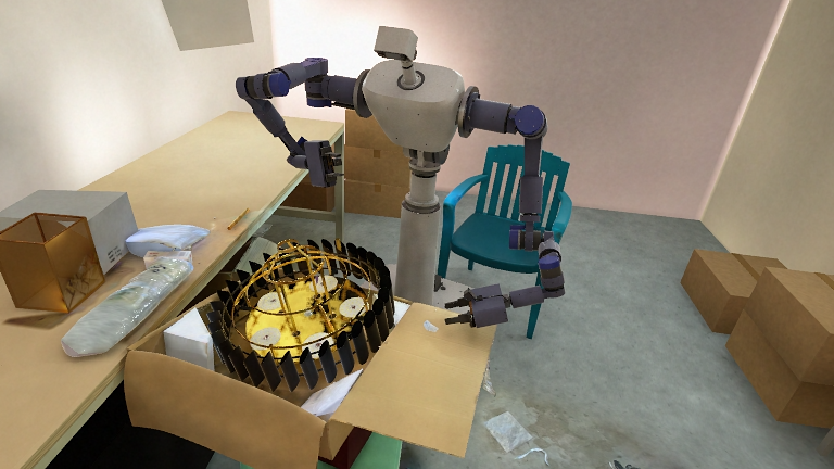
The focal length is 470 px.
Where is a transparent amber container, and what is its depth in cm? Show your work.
Location: (29, 275)
Edge pixels: (33, 212), (63, 312)
Size in the image = √((63 − 33)² + (312 − 212)²) = 104 px
Physical size ≈ 27.4 cm
Distance = focal length × physical size / size in the image = 470 × 27.4 / 104 = 123.8 cm
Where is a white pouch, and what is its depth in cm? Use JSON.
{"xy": [180, 233], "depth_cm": 145.3}
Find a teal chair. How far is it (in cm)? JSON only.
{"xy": [468, 240], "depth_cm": 244.5}
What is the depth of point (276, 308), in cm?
136.2
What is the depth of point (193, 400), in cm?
104.2
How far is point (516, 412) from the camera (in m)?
2.042
